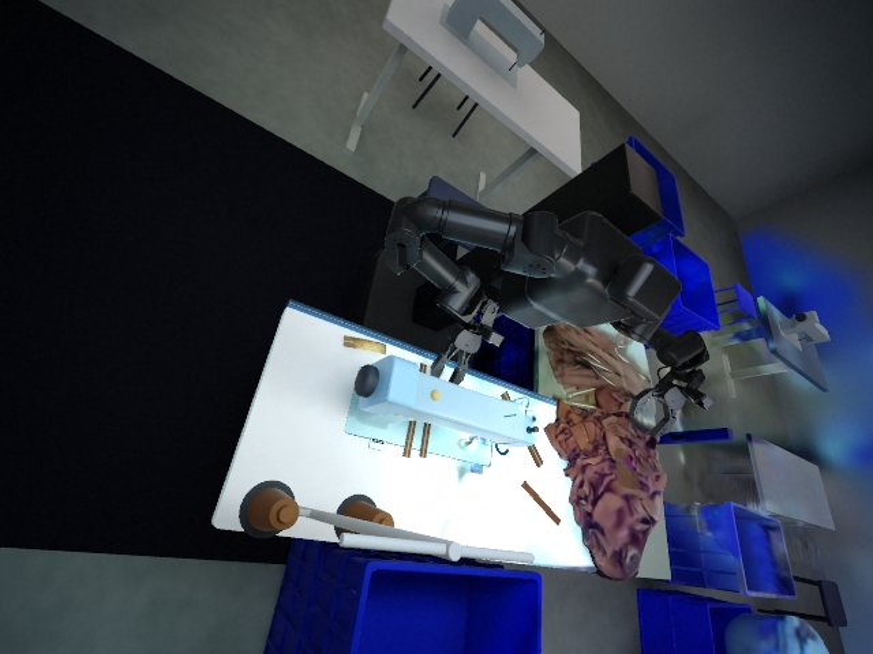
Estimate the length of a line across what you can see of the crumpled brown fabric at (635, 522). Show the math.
True size ~ 12.8 cm
Edges: (618, 529), (654, 516)
Apparent size = sqrt((654 - 618)**2 + (529 - 516)**2) = 38 px
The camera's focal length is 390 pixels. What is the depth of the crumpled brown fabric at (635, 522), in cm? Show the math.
Distance from the camera = focal length * true size / apparent size = 390 * 12.8 / 38 = 131.4 cm
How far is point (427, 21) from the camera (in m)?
1.70
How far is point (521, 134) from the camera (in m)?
1.91
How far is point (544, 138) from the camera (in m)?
1.98
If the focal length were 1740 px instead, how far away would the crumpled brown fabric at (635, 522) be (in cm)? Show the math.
Distance from the camera = focal length * true size / apparent size = 1740 * 12.8 / 38 = 586.1 cm
